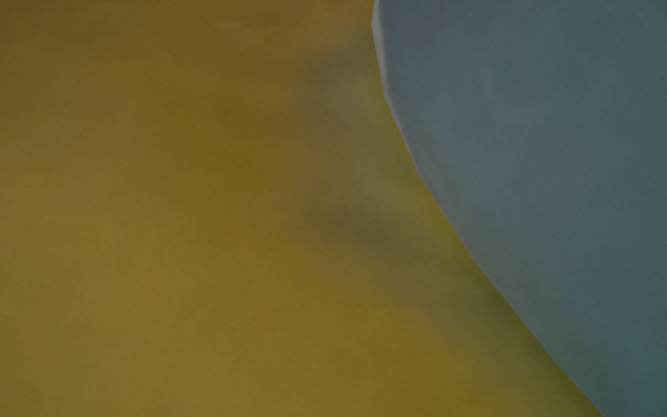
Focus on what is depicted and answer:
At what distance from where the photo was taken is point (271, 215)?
0.120 meters

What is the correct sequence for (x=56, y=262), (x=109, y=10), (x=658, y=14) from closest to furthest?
(x=658, y=14), (x=56, y=262), (x=109, y=10)

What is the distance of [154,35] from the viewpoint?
14.0 centimetres

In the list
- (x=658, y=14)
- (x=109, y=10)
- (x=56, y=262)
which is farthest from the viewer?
(x=109, y=10)

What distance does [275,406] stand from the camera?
0.111 m

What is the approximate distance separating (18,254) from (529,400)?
6.8 cm

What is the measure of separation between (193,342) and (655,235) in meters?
0.055

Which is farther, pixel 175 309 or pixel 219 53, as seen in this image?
pixel 219 53

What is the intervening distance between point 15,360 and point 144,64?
48 mm

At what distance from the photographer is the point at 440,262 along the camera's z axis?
4.97 inches

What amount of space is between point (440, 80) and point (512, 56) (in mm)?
12

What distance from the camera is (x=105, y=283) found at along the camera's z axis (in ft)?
0.381

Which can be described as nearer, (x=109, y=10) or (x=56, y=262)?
(x=56, y=262)

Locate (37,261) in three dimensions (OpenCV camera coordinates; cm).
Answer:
(-3.9, 0.7, 12.0)

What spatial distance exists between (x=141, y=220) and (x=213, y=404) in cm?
2.7

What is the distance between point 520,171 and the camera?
0.110m

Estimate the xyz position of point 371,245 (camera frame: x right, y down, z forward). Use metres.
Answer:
(0.005, 0.005, 0.123)

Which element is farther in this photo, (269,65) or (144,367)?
(269,65)

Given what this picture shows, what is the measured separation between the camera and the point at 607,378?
0.101 m

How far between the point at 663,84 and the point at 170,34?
0.248ft

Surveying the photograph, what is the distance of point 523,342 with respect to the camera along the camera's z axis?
0.119 m

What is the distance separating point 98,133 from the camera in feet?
0.424

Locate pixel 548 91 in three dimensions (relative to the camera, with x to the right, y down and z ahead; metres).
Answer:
(0.025, -0.014, 0.107)
